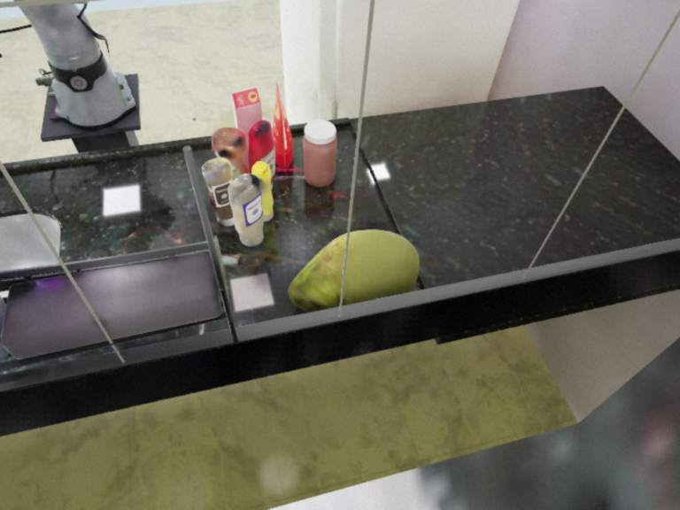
[INFO] the grey dish rack at (218, 269) observed depth: 59 cm
[INFO] the surface at (276, 222) depth estimate: 105 cm
[INFO] Distance (the grey dish rack at (218, 269), the pale squeeze bottle at (248, 216)): 35 cm
[INFO] farther from viewpoint the surface at (47, 116) vs the pale squeeze bottle at (248, 216): the surface at (47, 116)
[INFO] distance camera to the surface at (501, 208): 109 cm
[INFO] 3D dist the surface at (167, 252) to the surface at (47, 116): 83 cm
[INFO] the surface at (581, 130) camera range: 127 cm
